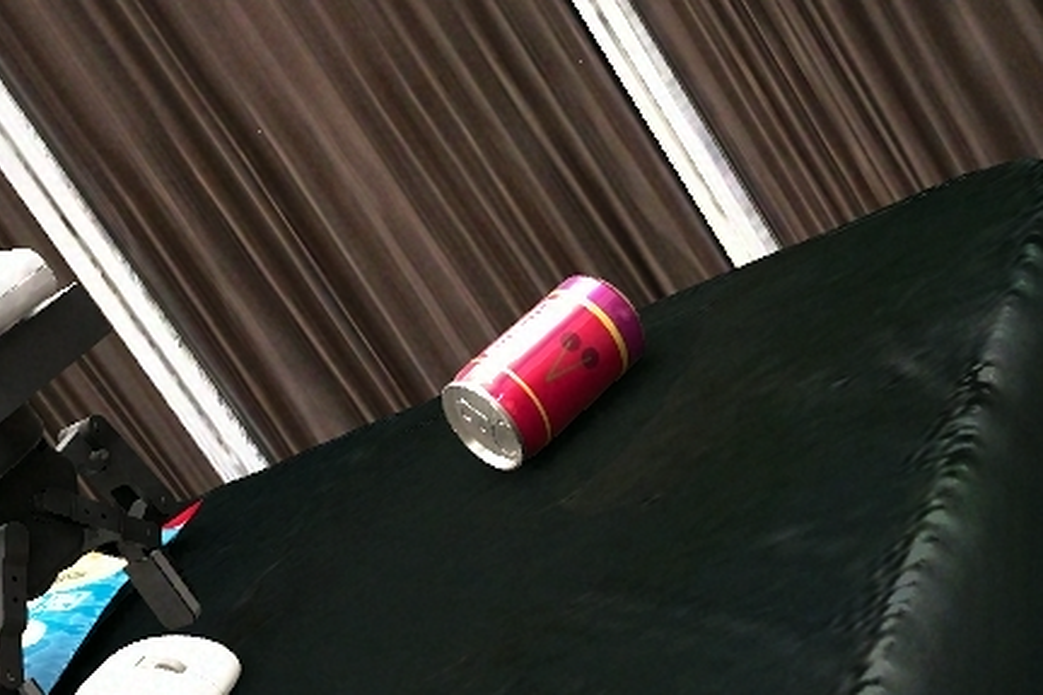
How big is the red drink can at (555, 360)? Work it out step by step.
Physical size ≈ 10.0 cm
Opposite edges: (463, 443), (625, 299)
Apparent size = √((625 - 463)² + (443 - 299)²) = 217 px
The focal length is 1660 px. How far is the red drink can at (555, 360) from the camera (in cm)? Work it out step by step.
Distance = focal length · physical size / apparent size = 1660 · 10.0 / 217 = 76.5 cm
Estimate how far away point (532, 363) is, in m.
0.74
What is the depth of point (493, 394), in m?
0.73
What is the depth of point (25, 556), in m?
0.70
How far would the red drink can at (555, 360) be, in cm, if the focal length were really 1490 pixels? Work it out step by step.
Distance = focal length · physical size / apparent size = 1490 · 10.0 / 217 = 68.7 cm
